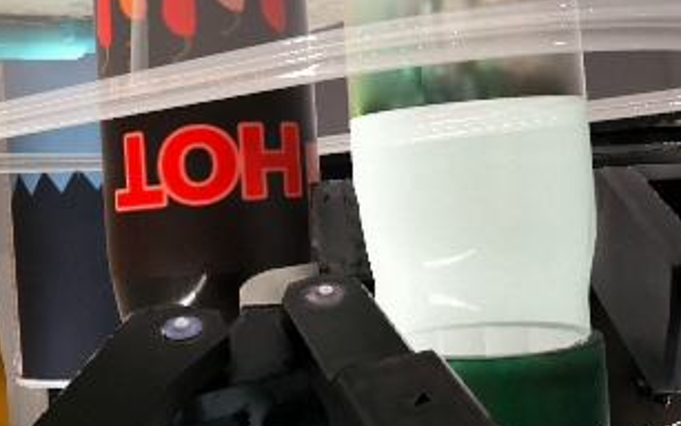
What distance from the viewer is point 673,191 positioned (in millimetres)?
1032

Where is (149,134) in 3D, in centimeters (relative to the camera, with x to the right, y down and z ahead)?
(-3.8, -1.5, 18.9)

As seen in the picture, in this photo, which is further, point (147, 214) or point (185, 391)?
point (147, 214)

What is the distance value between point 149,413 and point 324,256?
4.4 centimetres

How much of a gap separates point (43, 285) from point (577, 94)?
282 mm

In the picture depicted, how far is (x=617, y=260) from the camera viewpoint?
158 millimetres

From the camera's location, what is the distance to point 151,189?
0.189 metres

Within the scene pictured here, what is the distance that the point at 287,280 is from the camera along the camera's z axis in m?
0.140

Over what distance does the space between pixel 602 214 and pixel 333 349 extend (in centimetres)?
7.0

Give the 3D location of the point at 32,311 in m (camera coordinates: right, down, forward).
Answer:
(-0.126, 0.040, 0.393)

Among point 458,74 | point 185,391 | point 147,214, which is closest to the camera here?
point 185,391

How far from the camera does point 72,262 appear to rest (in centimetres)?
38.5

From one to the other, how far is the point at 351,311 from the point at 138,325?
0.026 m

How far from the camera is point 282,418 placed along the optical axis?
0.418 feet

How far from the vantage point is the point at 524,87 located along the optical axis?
0.504ft

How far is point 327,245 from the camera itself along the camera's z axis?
0.474 ft

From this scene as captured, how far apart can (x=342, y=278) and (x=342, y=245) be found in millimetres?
16

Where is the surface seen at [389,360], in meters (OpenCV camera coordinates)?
(0.005, 0.016, 0.104)

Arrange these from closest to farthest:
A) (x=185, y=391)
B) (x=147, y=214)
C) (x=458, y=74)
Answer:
(x=185, y=391) < (x=458, y=74) < (x=147, y=214)

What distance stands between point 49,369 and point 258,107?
0.238m

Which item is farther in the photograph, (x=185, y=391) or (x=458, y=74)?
(x=458, y=74)

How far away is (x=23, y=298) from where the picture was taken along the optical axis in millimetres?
397
